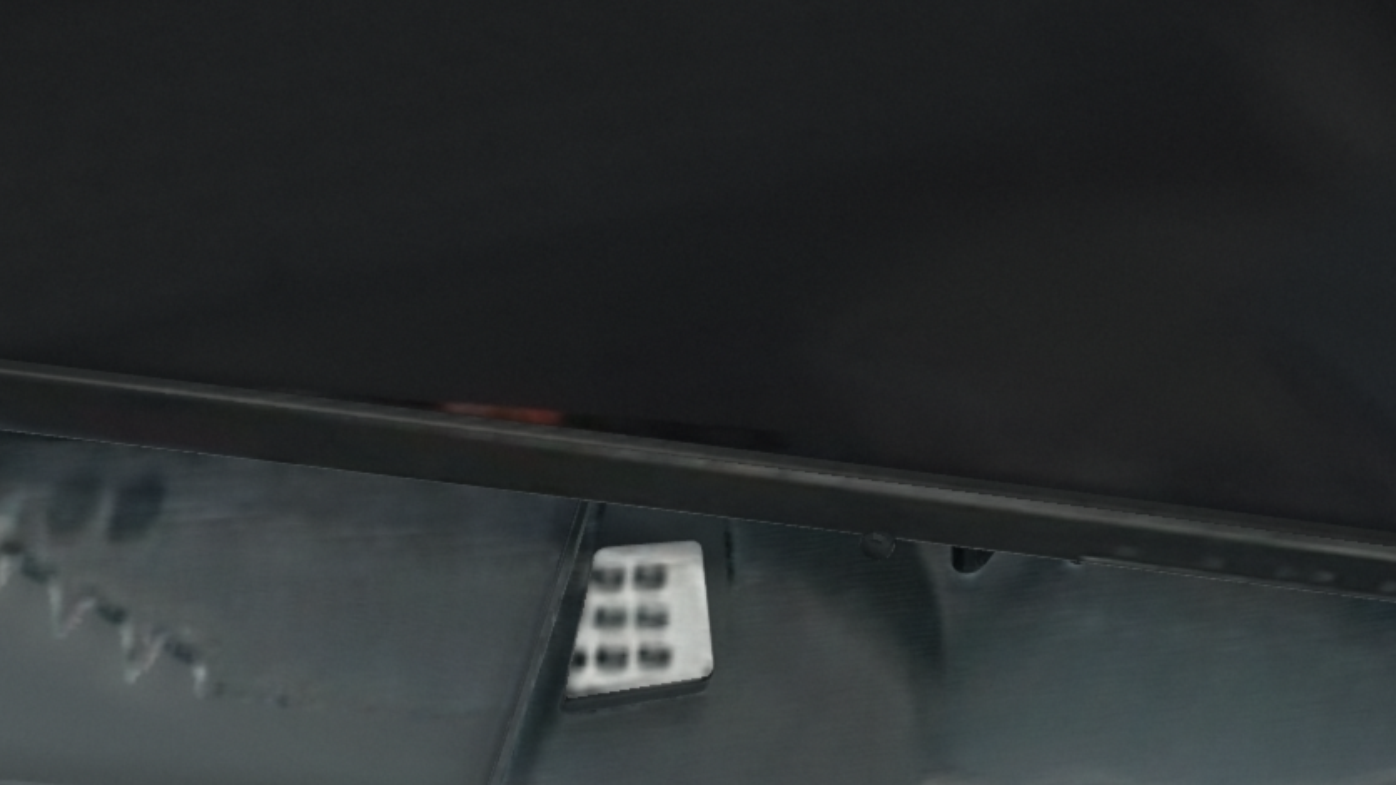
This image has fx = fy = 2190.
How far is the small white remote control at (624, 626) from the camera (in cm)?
55.6
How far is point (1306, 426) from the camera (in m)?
0.45
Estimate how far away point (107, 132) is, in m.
0.41
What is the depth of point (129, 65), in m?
0.40
